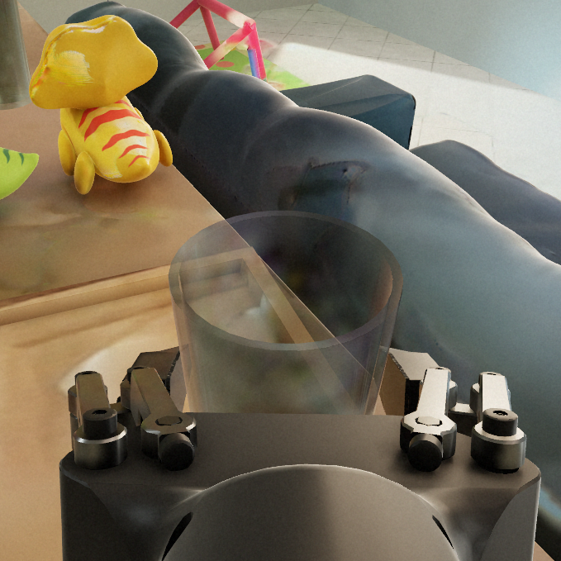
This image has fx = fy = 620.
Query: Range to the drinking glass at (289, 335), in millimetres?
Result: Somewhere near 243 millimetres.
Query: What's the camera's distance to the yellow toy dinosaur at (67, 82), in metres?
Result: Its depth is about 0.486 metres.
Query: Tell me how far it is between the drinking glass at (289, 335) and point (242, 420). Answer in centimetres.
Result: About 10.4 centimetres.
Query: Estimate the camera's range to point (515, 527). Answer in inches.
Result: Somewhere near 4.5 inches.
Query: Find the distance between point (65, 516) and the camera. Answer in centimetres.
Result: 11.6 centimetres, roughly.
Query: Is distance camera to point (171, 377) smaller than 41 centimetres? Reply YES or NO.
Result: YES.
